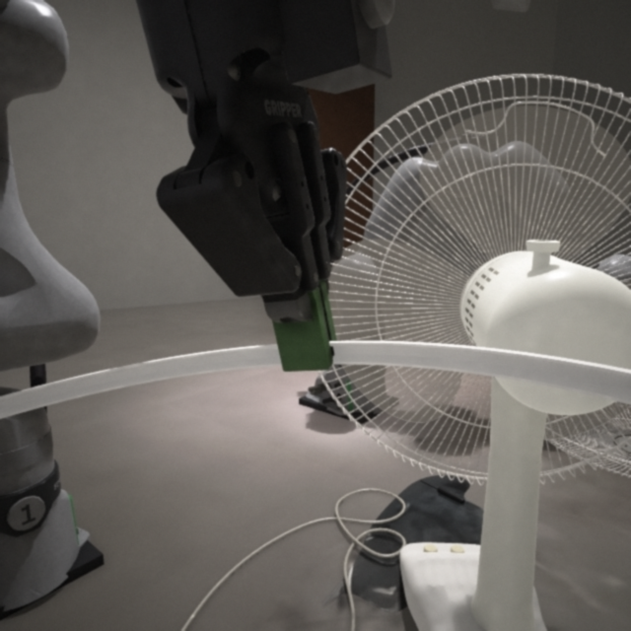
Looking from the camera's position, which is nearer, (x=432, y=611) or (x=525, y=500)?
(x=525, y=500)

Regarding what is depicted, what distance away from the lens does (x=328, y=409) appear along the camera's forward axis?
1208 mm

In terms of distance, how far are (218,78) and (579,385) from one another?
160 mm

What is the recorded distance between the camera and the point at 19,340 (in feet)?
1.847

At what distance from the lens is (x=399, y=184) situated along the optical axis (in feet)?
3.506

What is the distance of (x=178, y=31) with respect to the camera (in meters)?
0.163

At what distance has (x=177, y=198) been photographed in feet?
0.504

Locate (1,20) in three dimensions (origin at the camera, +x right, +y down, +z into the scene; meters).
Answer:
(-0.318, -0.299, 0.488)

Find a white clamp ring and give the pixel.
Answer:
(460, 357)

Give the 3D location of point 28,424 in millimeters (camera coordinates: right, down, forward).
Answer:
(-348, 132, 585)

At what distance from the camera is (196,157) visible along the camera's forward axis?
0.161 metres

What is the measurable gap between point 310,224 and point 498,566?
42.9 cm

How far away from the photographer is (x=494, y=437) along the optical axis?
1.507 feet

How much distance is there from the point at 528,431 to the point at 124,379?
354mm

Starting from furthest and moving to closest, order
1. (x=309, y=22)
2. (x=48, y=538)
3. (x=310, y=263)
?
(x=48, y=538)
(x=310, y=263)
(x=309, y=22)

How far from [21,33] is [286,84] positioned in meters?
0.467

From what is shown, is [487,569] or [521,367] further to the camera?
[487,569]

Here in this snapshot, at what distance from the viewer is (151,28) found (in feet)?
0.563
